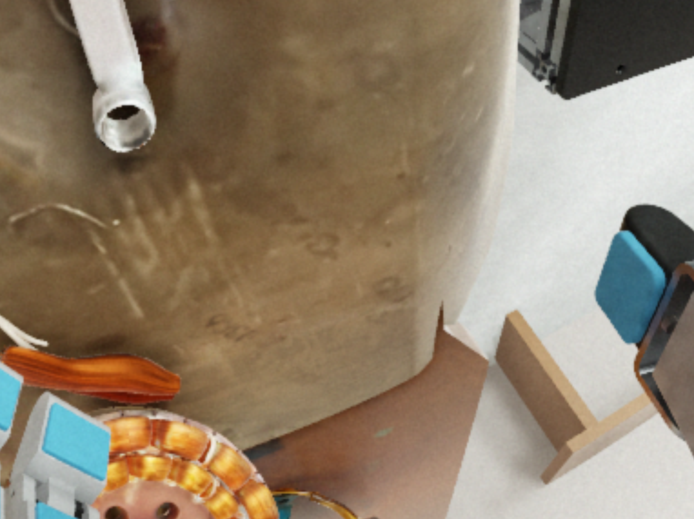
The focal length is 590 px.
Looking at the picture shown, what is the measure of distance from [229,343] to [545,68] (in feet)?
1.066

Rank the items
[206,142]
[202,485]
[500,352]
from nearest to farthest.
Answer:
[206,142] < [202,485] < [500,352]

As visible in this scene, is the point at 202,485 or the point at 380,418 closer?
the point at 202,485

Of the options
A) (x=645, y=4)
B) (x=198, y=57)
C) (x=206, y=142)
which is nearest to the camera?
(x=198, y=57)

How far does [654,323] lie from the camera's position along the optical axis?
0.377 ft

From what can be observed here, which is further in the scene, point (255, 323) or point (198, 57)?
point (255, 323)

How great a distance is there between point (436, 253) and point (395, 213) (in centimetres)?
4.8

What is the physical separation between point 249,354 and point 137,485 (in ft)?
0.247

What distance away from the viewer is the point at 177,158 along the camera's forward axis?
16.1 cm

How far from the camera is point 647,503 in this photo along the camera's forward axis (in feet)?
5.195

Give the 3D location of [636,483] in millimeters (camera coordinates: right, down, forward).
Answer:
(889, 731, 1628)

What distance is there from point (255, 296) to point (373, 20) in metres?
0.116

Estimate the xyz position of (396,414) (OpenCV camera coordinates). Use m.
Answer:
(0.033, 0.107, 0.396)

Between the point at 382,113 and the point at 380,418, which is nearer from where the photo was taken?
the point at 382,113

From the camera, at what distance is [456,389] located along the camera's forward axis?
40.9cm

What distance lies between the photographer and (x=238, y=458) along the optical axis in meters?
0.246

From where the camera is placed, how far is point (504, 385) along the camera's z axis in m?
1.888

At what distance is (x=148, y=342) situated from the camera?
0.716ft

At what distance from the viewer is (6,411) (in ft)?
0.482

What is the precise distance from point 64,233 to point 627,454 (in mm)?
1918

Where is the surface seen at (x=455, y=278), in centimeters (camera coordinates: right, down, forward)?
(5.5, 1.0, 30.0)

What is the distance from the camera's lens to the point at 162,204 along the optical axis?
17.2cm

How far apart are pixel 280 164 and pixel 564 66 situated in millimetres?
300
